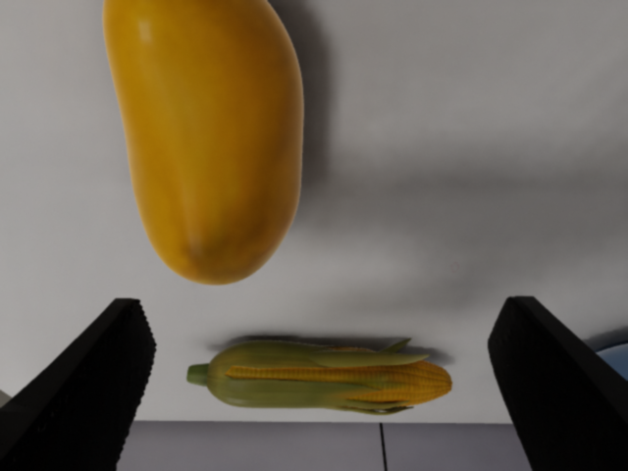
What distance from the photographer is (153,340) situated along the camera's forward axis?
11.0 centimetres

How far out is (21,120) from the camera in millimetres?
158

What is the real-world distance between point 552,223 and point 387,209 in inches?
3.53

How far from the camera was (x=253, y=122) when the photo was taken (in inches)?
4.04

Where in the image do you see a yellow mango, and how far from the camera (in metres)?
(221,188), 0.110 metres

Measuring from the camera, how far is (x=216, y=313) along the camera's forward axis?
271mm

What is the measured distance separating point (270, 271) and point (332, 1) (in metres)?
0.150

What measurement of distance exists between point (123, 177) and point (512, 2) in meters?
0.170

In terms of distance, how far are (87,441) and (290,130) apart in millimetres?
92

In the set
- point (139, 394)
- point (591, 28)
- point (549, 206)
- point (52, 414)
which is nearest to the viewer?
point (52, 414)

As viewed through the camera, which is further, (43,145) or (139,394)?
(43,145)

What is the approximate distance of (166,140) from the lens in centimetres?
9.9

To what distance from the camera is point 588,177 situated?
0.181 metres

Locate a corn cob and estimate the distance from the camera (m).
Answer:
(268, 371), 0.272 m

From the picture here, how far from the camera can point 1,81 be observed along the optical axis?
146 millimetres

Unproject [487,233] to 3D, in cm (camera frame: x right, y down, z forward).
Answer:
(9.4, -0.1, 20.9)

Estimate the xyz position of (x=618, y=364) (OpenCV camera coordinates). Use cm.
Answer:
(20.6, 8.7, 26.1)

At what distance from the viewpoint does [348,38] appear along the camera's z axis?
0.441 feet

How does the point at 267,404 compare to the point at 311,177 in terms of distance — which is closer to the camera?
the point at 311,177
